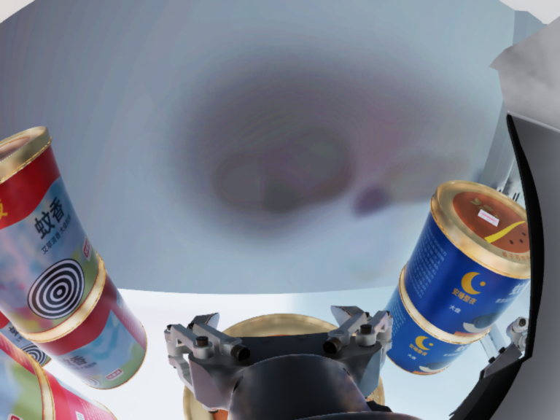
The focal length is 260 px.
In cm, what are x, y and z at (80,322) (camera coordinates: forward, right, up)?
(17.3, -18.2, -10.3)

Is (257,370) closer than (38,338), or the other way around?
(257,370)

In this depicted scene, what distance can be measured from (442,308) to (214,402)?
8.30 inches

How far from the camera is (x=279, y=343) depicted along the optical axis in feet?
0.396

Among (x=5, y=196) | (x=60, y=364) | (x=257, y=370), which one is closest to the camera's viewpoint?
(x=257, y=370)

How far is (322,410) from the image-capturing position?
0.159ft

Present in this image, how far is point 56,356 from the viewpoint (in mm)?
166

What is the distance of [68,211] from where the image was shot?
172 millimetres

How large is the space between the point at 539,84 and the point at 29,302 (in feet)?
0.858

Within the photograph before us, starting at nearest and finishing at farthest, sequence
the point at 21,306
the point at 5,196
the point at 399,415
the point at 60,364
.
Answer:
1. the point at 399,415
2. the point at 5,196
3. the point at 21,306
4. the point at 60,364

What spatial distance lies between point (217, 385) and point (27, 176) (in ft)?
0.590

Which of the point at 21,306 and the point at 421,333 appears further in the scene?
the point at 421,333

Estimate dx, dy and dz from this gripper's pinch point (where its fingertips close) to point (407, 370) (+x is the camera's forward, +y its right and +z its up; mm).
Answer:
(42, 169, -117)

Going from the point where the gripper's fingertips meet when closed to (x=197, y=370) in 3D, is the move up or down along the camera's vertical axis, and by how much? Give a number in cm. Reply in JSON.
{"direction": "up", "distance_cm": 2.0}

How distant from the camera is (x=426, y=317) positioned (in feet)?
0.714

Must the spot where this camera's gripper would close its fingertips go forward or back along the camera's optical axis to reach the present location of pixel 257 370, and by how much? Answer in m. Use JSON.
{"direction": "back", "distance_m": 0.143}

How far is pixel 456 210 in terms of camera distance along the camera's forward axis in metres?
0.200

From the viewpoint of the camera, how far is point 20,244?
118mm

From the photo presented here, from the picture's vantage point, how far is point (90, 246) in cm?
21.2

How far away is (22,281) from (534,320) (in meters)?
0.242

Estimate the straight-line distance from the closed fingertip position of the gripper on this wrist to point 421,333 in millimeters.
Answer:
160

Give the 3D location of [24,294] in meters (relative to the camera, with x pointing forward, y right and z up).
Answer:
(0.124, -0.198, -0.066)

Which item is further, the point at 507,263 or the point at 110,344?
the point at 110,344

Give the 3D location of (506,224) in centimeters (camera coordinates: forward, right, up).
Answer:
(18.0, 21.4, -1.3)

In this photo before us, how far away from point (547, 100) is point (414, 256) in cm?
27.0

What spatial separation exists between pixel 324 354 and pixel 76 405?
0.782 ft

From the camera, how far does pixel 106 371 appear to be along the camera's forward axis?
0.690 feet
